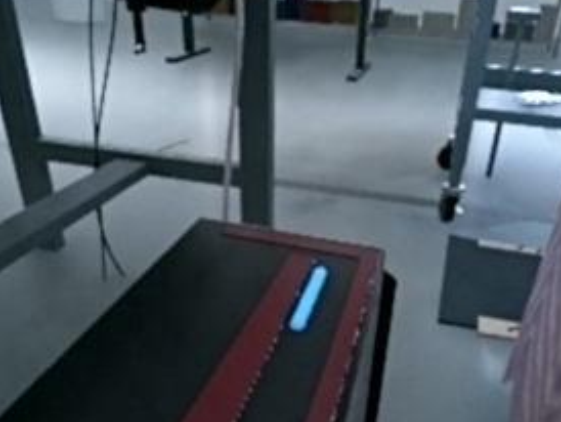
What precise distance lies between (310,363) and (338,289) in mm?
104

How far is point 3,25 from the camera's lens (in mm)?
1322

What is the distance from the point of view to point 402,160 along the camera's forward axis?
2338mm

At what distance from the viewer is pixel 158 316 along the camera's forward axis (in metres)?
0.42

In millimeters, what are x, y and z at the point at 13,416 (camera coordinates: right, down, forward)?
(-157, 124, 326)

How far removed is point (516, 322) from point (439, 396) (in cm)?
33.9

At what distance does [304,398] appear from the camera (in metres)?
0.34

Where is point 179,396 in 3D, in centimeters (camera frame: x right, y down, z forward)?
(-6.3, 11.9, 34.2)

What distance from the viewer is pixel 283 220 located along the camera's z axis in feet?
5.75

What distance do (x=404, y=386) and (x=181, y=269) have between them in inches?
27.39

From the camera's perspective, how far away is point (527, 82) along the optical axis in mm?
2043

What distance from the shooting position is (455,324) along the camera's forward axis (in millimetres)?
1217

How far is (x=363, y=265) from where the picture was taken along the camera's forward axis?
502 mm

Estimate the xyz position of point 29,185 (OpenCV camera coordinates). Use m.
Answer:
(-0.619, -0.048, 1.468)

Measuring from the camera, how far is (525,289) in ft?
4.45
